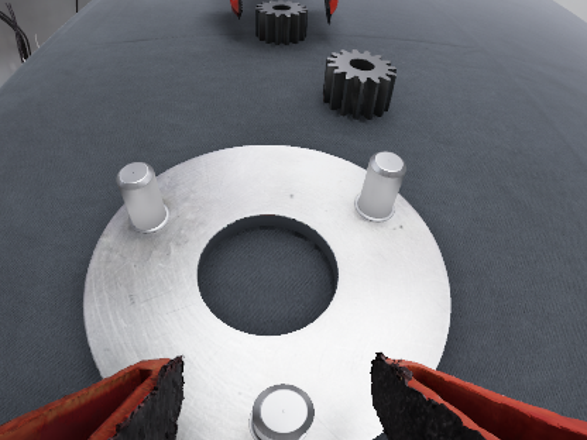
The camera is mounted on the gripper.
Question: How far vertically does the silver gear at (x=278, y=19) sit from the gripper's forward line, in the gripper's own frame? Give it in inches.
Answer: up by 7.3

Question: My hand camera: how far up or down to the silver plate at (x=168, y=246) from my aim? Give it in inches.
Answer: up by 1.1

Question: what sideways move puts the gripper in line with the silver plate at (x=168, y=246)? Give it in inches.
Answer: left by 1.5

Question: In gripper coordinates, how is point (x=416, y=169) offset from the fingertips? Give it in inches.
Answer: right by 3.0 / up by 2.4 / forward by 3.7

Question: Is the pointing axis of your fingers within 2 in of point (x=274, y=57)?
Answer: no

